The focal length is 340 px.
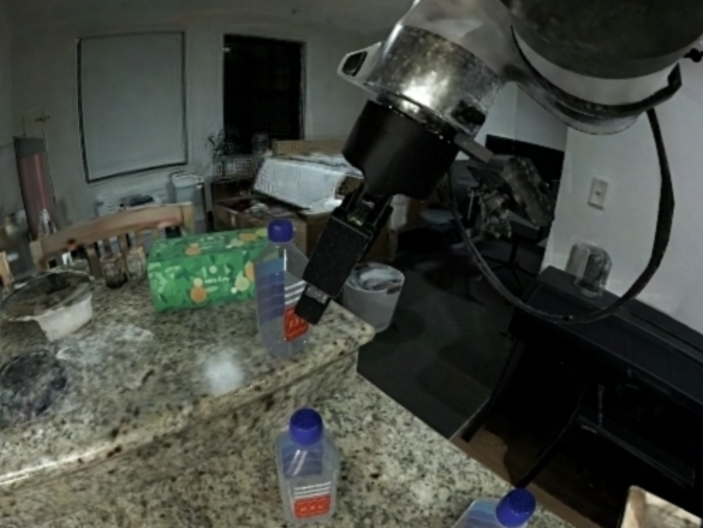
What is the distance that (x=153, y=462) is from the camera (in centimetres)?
32.2

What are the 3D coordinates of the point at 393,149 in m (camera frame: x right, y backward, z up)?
(0.027, -0.203, 0.072)

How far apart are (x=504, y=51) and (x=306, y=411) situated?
0.318 meters

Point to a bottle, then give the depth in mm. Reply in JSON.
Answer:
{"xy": [306, 489], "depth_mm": 275}

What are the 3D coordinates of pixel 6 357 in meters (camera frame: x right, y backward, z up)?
(-0.567, -0.331, -0.145)

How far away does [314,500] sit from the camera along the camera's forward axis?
290 mm

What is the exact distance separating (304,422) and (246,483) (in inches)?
7.90

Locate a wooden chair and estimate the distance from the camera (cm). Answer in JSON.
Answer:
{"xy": [128, 222], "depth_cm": 76.0}

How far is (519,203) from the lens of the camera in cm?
17.7

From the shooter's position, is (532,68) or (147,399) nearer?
(532,68)

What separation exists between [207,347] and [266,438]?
0.160 metres

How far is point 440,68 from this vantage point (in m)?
0.174

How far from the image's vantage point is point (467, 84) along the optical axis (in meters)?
0.178

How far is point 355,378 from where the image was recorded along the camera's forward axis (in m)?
0.574

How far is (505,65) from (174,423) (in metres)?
0.452

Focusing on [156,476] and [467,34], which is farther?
[156,476]

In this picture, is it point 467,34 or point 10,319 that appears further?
point 10,319

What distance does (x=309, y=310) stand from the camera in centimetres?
26.2

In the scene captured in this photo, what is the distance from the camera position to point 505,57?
0.171 metres
